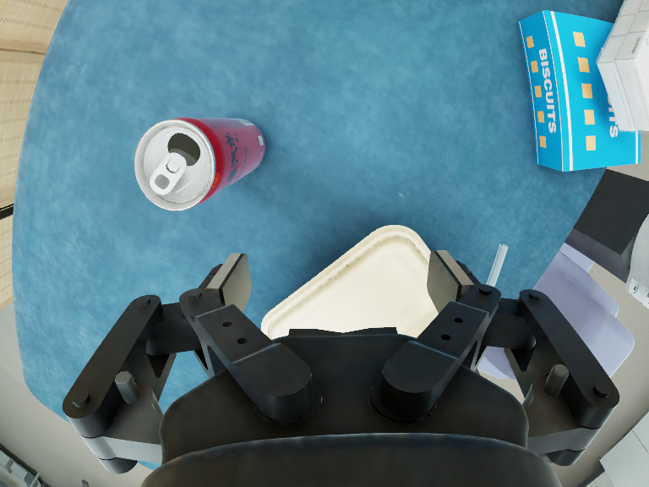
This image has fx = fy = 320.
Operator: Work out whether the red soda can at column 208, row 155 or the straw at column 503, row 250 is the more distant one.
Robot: The straw
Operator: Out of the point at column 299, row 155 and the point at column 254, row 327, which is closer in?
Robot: The point at column 254, row 327
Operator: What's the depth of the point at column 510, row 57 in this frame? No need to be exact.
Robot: 26 cm
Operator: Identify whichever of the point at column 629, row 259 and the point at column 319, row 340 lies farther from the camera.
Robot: The point at column 629, row 259
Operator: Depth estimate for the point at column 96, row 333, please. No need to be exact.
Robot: 40 cm
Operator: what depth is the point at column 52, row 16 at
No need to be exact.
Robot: 54 cm
